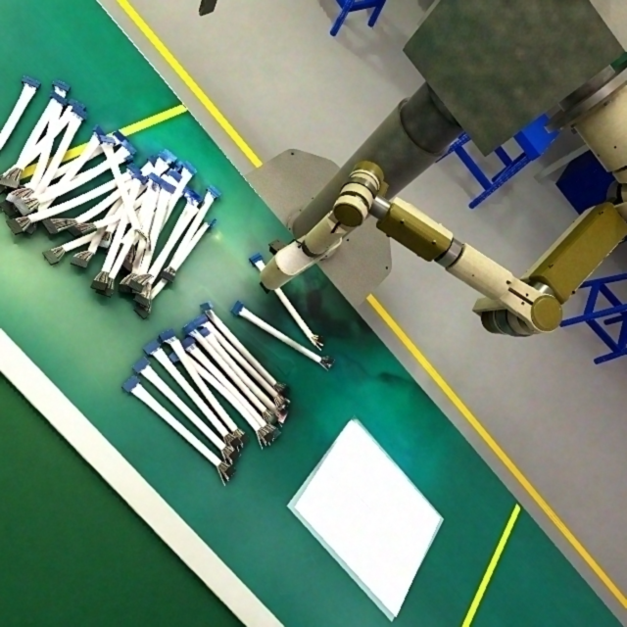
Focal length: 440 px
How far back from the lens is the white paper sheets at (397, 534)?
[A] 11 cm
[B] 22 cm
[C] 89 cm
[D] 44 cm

C

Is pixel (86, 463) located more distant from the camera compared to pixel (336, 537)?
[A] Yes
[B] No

B

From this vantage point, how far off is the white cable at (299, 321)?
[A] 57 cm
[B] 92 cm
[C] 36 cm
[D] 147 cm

B

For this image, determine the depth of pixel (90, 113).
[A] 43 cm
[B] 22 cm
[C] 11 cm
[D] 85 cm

D

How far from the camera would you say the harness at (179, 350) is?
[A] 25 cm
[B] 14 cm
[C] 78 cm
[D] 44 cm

C

